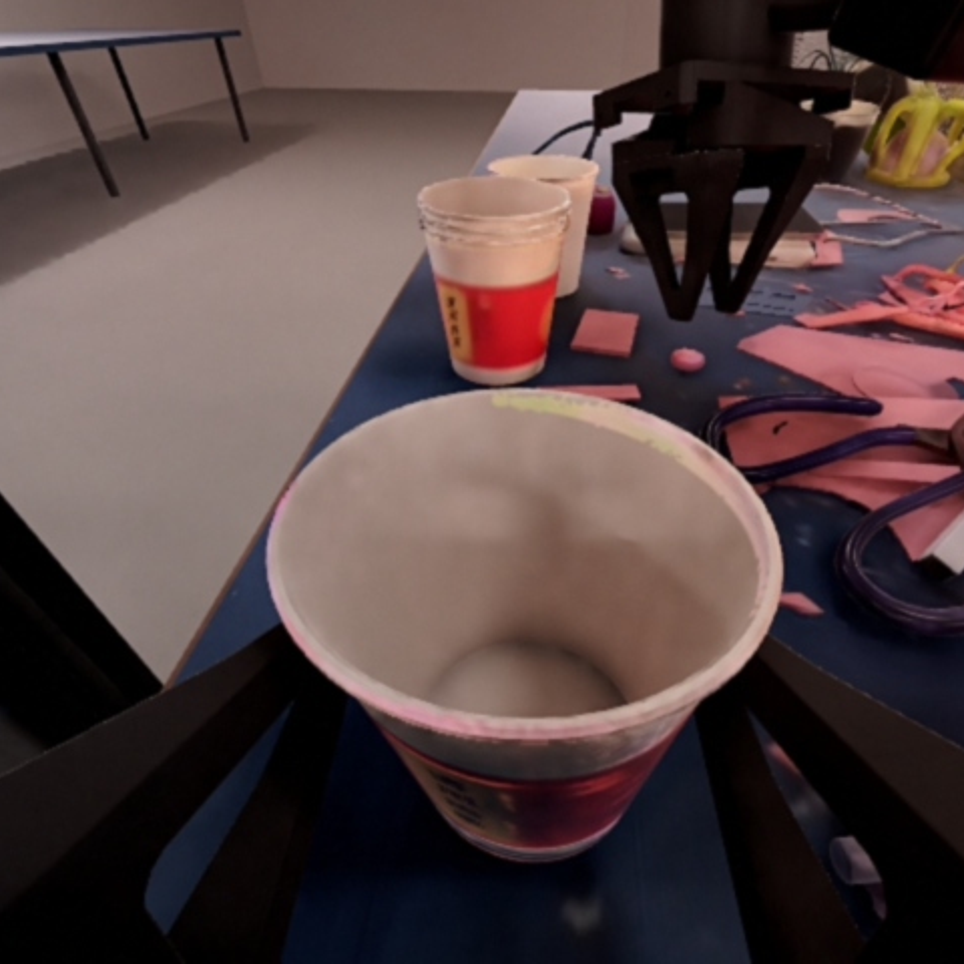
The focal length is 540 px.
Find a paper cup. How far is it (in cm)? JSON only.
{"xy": [468, 521], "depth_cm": 12.9}
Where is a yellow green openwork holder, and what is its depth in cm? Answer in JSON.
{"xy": [928, 145], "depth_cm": 61.9}
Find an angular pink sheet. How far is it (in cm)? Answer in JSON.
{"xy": [836, 350], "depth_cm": 32.6}
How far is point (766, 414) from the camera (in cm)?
27.2
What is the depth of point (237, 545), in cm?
119.3
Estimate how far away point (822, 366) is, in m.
0.31
